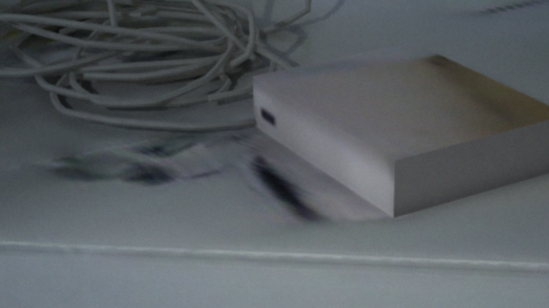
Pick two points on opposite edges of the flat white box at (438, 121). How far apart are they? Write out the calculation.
Physical size: about 11.4 cm
Endpoints: (296, 152), (538, 100)
Apparent size = sqrt((538 - 296)^2 + (152 - 100)^2) = 248 px
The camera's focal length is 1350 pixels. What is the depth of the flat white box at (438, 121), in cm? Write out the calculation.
Distance = focal length * physical size / apparent size = 1350 * 11.4 / 248 = 62.1 cm
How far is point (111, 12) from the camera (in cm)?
77.6
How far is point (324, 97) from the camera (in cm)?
63.1
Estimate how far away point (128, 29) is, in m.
0.72
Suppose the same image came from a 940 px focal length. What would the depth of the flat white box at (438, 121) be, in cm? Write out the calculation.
Distance = focal length * physical size / apparent size = 940 * 11.4 / 248 = 43.2 cm
